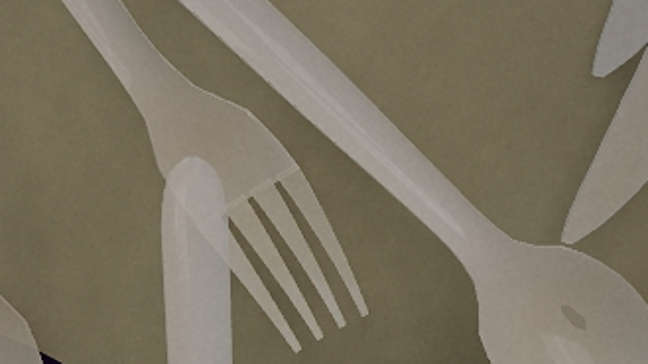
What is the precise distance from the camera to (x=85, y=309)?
0.612ft

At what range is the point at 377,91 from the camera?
17.7 centimetres

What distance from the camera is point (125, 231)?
0.18 metres

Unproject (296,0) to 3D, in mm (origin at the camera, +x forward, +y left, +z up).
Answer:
(171, 5, 33)

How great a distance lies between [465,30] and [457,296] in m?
0.05

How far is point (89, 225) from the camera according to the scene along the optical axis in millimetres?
181

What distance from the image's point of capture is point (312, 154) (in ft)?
0.59

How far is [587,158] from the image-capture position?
182mm

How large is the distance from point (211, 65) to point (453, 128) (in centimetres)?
4.7

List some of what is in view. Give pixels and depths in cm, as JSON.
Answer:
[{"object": "white spoon", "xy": [188, 298], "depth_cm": 14.9}]

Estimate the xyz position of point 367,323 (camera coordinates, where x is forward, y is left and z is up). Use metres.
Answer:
(0.190, -0.009, -0.029)

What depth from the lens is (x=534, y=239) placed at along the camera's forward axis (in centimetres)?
18.7

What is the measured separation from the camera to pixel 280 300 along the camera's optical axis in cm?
18.8
